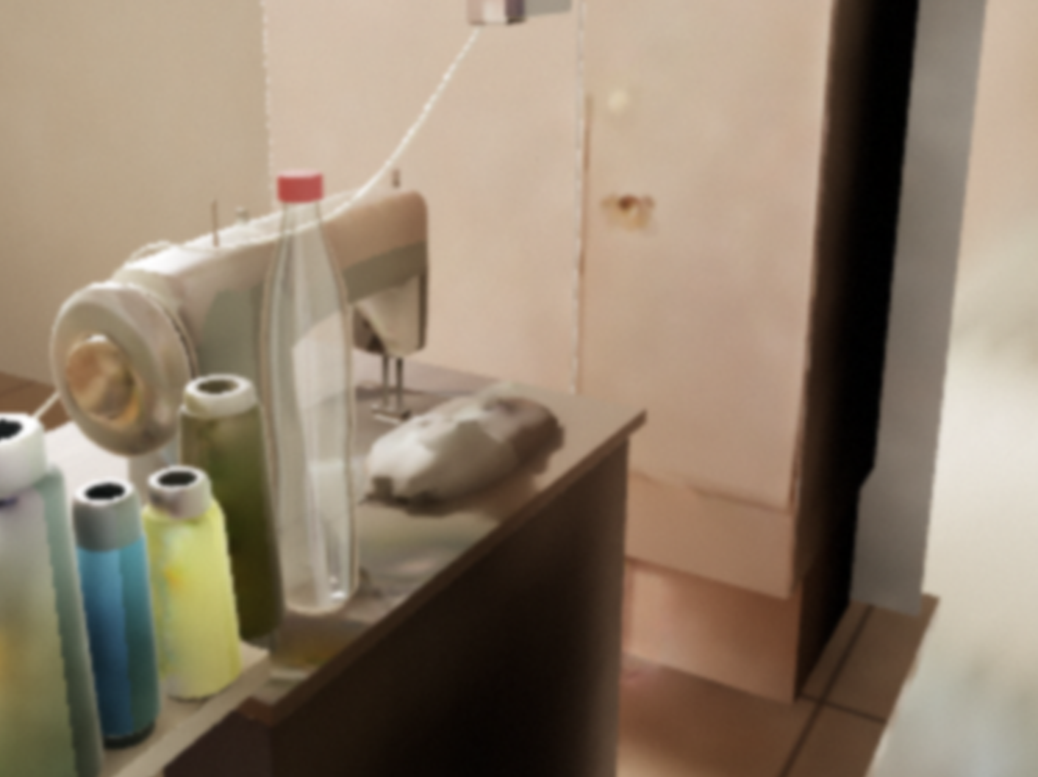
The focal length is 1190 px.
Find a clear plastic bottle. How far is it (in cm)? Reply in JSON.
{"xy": [320, 550], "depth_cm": 82.4}
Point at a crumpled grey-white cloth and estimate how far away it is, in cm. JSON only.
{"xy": [398, 462], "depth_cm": 104.9}
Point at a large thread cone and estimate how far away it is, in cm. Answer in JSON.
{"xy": [4, 667], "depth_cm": 54.6}
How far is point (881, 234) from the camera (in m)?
1.975
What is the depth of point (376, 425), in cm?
118.3
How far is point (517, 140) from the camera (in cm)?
184.0
